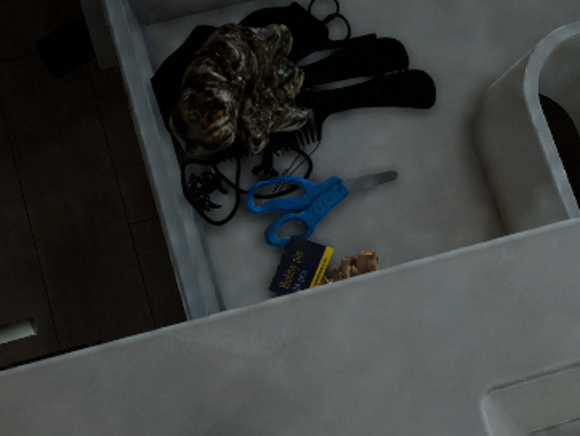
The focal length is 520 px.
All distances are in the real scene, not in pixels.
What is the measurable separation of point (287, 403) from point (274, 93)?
0.327m

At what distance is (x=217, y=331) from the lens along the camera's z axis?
0.564 feet

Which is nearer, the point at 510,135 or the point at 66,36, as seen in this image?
the point at 510,135

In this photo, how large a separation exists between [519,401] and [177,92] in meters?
0.346

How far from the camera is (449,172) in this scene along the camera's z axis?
0.501 meters

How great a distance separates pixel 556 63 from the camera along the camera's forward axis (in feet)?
1.687

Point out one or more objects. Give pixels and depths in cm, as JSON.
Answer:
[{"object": "black comb", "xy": [346, 61], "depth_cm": 50.6}, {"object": "patterned scrunchie", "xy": [233, 72], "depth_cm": 42.2}]

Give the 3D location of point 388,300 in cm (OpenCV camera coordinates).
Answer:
(3.3, 3.0, 18.7)

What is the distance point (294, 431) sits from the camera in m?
0.168

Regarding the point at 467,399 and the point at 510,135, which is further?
the point at 510,135

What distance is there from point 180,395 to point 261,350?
0.104ft

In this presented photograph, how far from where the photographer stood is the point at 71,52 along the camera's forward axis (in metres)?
1.023

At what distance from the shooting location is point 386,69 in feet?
1.681

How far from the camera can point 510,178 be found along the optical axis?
1.573ft

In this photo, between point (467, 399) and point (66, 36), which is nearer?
point (467, 399)

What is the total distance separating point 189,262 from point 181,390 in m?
0.207

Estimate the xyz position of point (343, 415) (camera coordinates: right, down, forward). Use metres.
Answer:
(0.018, 0.068, 0.173)

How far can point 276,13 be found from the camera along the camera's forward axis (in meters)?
0.503
